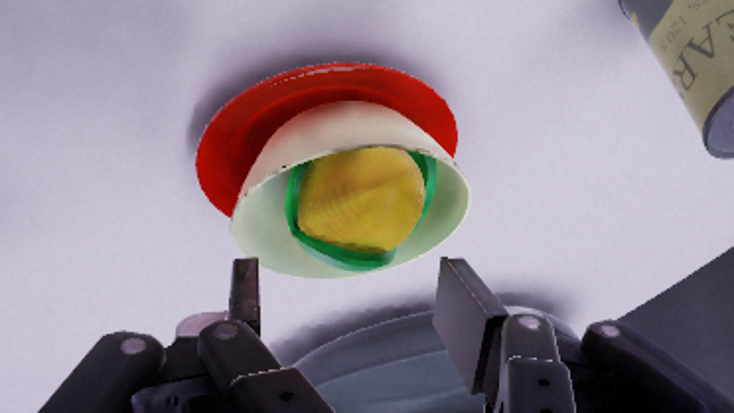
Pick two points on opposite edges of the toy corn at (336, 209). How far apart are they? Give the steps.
Physical size ≈ 4.7 cm
Edges: (286, 209), (427, 209)
Apparent size = 427 − 286 = 141 px
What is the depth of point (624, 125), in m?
0.23
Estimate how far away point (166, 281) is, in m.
0.32
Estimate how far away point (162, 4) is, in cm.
16.9
